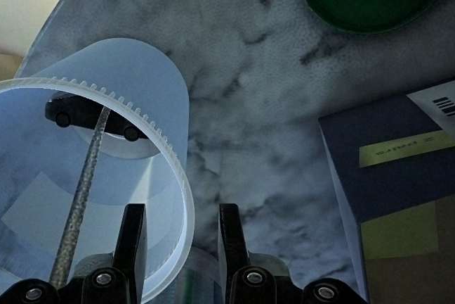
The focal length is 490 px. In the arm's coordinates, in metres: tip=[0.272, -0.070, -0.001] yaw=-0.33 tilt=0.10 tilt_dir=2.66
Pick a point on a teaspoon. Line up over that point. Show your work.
Teaspoon: at (69, 248)
Spot straight below the gripper: (185, 202)
Gap right in the picture ≈ -0.059 m
Gap up in the picture ≈ -0.043 m
Picture right, in the arm's axes = (cos(yaw), sin(yaw)) = (cos(-0.33), sin(-0.33)) = (0.946, -0.324)
Picture up, in the arm's axes = (-sin(yaw), cos(yaw)) = (0.324, 0.946)
Move = gap right * picture right + gap up * picture up = -0.059 * (0.946, -0.324) + (-0.043) * (0.324, 0.946) = (-0.070, -0.022) m
Goal = tip + move = (0.272, -0.070) + (-0.070, -0.022) = (0.202, -0.092) m
Distance to move = sqrt((-0.070)^2 + (-0.022)^2) = 0.073 m
Lined up to begin with (within 0.02 m)? 0.073 >= 0.02, so no
